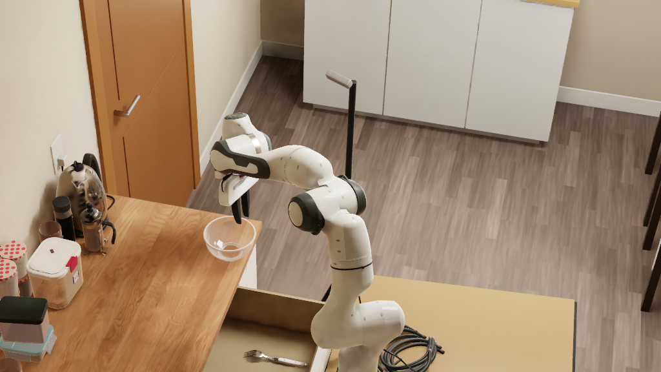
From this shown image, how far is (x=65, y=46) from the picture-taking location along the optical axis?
3446mm

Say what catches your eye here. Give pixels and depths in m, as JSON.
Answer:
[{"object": "fork", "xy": [257, 353], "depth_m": 3.445}, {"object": "black-lidded container", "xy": [13, 336], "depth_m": 3.103}, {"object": "clear plastic bowl", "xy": [233, 245], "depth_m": 3.521}]

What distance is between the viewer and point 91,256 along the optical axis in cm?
347.4

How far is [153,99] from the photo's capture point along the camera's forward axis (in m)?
4.31

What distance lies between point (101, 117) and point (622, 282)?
7.528 feet

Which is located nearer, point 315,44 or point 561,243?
point 561,243

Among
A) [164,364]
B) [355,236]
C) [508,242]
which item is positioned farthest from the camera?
[508,242]

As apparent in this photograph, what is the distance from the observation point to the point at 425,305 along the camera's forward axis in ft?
11.70

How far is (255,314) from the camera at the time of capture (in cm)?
354.1

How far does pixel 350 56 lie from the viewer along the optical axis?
5291mm

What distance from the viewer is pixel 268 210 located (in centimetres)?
501.4

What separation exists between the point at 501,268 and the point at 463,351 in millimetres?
1412

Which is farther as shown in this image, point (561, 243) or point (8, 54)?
point (561, 243)

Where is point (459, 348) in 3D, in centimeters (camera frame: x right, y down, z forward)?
(39.2, 49.1, 342.0)

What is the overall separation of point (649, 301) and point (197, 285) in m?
2.06

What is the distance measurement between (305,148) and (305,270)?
5.609 ft

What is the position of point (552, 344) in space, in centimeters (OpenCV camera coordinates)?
(67.3, 48.1, 342.7)

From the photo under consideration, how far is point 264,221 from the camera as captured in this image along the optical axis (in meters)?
4.96
